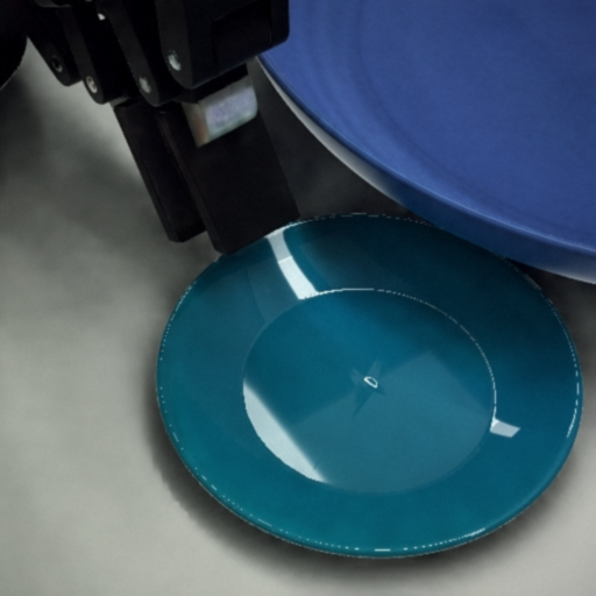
Which would the camera see as farther away: point (x=147, y=85) or point (x=16, y=99)?
Answer:
Point (x=16, y=99)
how far point (x=16, y=99) from the small teal plate seen at (x=476, y=375)
Answer:
6.3 in
Figure out whether point (x=364, y=513) or point (x=330, y=296) is nearer the camera.
Answer:
Point (x=364, y=513)
depth from camera for the small teal plate seen at (x=476, y=375)
Answer:
11.6 in
How far is point (x=416, y=414) from me, looking through this camera?
Answer:
11.3 in
What's the depth of point (x=104, y=213) in this frame?
Answer:
13.1 in
Depth of point (x=421, y=309) from the viewer?
Answer:
12.2 in
